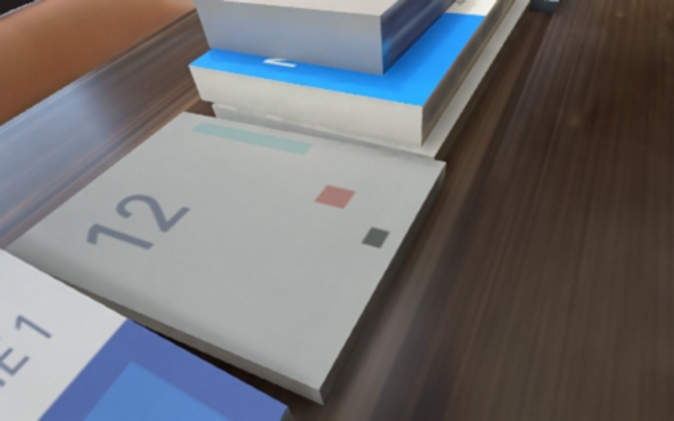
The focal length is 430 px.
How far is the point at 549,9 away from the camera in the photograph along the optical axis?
42.8 centimetres

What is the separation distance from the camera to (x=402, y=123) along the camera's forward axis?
0.883 ft

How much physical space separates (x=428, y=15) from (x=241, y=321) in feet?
0.83

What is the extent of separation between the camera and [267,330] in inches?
7.76

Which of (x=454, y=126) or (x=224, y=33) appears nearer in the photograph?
(x=454, y=126)

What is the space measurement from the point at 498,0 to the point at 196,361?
0.35m

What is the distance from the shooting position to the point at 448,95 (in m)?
0.30

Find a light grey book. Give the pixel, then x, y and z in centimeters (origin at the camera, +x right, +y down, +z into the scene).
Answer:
(225, 250), at (-6.1, 2.2, 23.5)

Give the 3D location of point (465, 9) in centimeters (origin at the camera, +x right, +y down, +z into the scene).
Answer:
(10.2, -15.9, 34.2)

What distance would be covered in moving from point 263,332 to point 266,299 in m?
0.02

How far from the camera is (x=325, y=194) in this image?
0.843 ft

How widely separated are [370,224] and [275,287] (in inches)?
2.43

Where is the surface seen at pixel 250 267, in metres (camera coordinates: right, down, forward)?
(-0.045, 0.030, 0.224)

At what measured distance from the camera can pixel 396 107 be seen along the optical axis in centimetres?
26.3

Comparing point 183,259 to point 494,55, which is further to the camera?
point 494,55

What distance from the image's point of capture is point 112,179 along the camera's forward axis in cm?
29.3

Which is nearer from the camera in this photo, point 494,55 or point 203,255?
point 203,255

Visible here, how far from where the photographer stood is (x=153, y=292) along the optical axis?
0.723 ft
